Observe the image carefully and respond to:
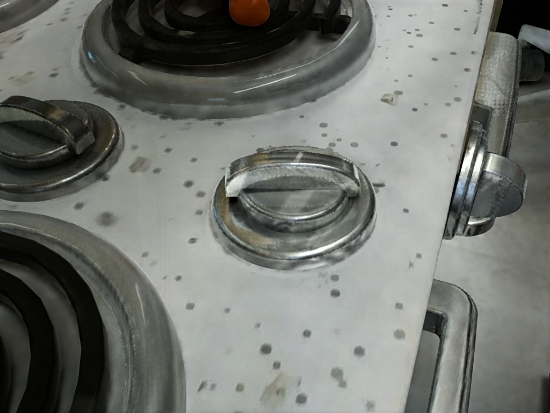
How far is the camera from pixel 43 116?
7.91 inches

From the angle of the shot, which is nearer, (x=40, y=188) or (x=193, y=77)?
(x=40, y=188)

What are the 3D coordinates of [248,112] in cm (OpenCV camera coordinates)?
(-1.0, -3.6, 22.9)

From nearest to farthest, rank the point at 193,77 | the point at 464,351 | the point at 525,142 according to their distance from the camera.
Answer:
the point at 193,77, the point at 464,351, the point at 525,142

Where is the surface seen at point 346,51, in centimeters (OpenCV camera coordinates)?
(2.9, -6.3, 24.2)

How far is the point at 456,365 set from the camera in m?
0.29

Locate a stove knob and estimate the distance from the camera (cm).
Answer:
[30,134], 20.8 cm

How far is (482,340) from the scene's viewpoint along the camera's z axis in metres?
0.80

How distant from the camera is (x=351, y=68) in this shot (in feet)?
0.80

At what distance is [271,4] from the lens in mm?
284

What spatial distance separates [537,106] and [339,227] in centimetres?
88.2

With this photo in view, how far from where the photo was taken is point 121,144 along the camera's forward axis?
21.9 cm

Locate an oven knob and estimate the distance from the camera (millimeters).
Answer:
(492, 196), 270 millimeters

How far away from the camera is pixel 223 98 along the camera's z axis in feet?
0.74

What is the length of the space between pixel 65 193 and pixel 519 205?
194 millimetres

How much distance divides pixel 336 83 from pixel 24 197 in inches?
4.94

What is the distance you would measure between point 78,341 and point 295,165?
7.8 centimetres

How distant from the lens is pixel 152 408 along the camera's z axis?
0.13m

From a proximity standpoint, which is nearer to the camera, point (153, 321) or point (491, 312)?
point (153, 321)
